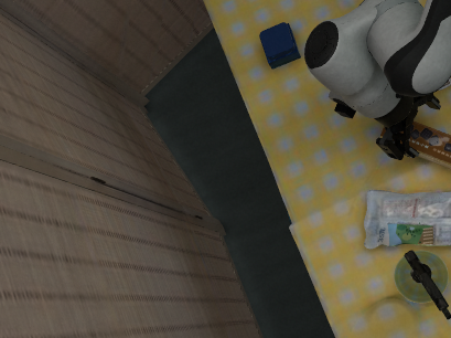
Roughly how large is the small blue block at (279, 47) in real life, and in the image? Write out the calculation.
True size ≈ 7.8 cm
Edge pixels: (273, 26), (285, 63)
Size in the image = √((285 - 273)² + (63 - 26)²) = 39 px
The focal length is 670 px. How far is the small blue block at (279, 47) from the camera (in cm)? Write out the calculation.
Depth = focal length × true size / size in the image = 670 × 7.8 / 39 = 134.0 cm
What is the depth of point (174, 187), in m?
1.94
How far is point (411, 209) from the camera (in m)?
1.26
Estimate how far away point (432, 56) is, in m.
0.90
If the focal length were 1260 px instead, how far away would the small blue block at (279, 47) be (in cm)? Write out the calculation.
Depth = focal length × true size / size in the image = 1260 × 7.8 / 39 = 252.0 cm
